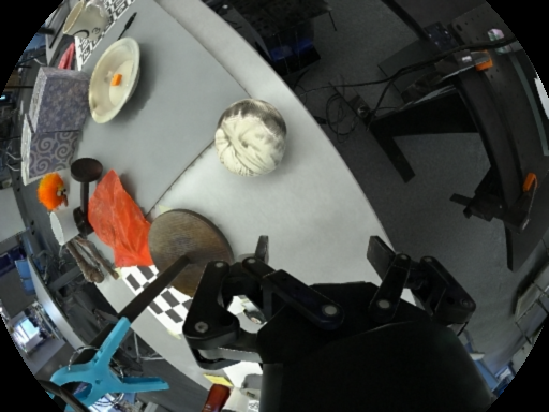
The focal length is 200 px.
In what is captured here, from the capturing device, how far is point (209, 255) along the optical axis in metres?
0.296

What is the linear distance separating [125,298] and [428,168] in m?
1.396

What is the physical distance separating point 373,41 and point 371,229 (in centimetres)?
107.5

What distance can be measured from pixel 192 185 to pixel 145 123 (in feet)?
0.441

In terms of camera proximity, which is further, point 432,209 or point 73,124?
point 432,209

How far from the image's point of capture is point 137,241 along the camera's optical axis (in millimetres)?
310

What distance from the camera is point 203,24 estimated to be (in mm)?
211

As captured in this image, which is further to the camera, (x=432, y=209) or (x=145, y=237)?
(x=432, y=209)

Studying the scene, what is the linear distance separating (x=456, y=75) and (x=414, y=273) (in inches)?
9.56

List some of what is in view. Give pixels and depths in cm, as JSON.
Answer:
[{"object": "twine ball", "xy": [251, 138], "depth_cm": 18.6}, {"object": "grey swirl tissue box", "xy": [58, 148], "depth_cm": 25.5}, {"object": "purple-grey floral tissue box", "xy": [73, 105], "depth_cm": 22.6}, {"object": "crumpled orange-red sheet", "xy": [106, 204], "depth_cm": 28.8}, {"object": "cream bowl", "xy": [114, 98], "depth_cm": 25.6}]

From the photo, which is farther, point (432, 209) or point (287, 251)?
point (432, 209)

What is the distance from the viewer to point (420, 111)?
0.378 m

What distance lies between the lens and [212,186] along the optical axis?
28.1 centimetres

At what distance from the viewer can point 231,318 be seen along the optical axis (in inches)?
2.79

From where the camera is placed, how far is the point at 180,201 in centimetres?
29.6

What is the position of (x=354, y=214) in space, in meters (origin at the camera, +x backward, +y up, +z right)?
(-0.260, -0.011, 0.108)

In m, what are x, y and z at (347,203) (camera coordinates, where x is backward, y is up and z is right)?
(-0.258, 0.004, 0.097)

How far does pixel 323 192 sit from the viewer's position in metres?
0.259
